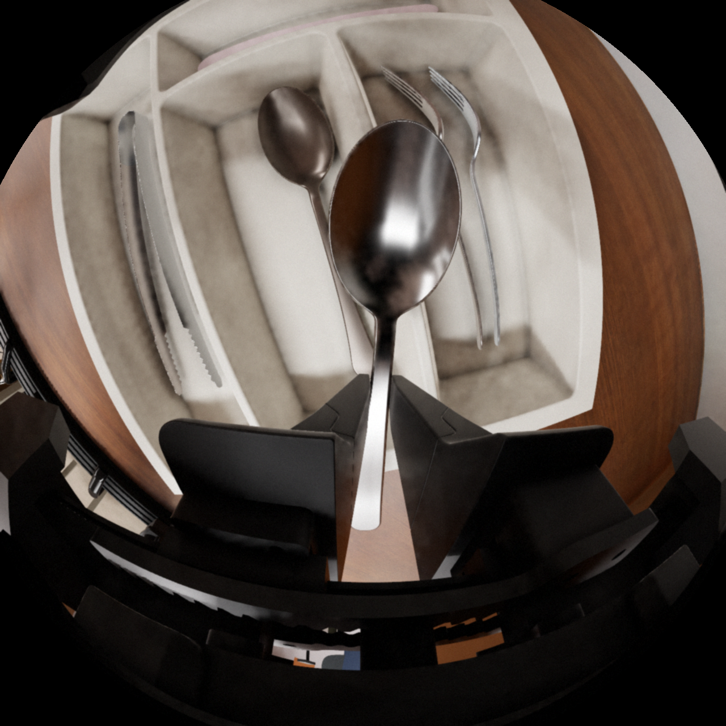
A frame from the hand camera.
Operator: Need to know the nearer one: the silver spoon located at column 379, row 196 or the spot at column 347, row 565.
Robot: The silver spoon located at column 379, row 196 is closer to the camera.
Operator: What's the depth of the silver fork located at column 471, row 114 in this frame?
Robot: Roughly 10.5 cm from the viewpoint.
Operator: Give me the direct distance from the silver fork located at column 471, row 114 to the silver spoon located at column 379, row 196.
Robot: About 11.2 cm apart.
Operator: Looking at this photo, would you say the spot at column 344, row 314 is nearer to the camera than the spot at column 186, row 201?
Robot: No.
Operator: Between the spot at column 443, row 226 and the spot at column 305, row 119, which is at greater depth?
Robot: the spot at column 305, row 119
